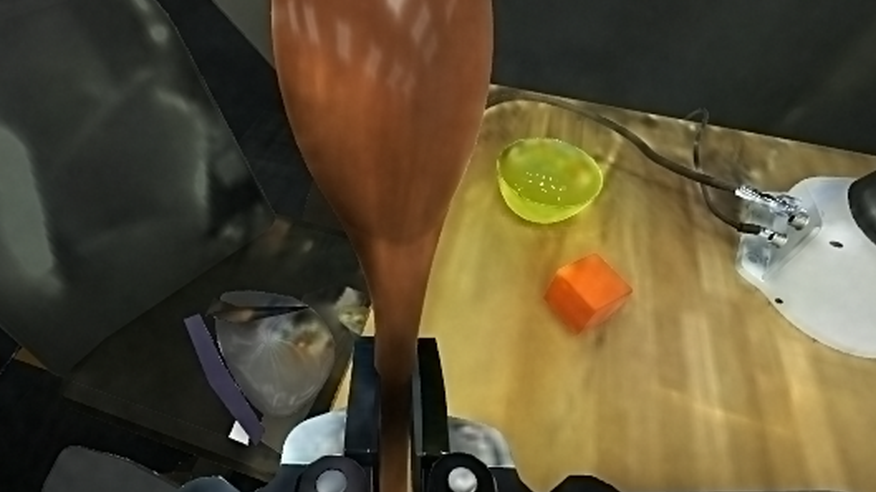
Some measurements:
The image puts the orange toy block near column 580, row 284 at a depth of 0.412 metres.
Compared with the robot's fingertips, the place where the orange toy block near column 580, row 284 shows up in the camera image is higher.
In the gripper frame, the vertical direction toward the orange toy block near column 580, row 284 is down.
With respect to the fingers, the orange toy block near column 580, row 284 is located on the right.
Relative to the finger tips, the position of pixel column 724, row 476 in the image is lower.
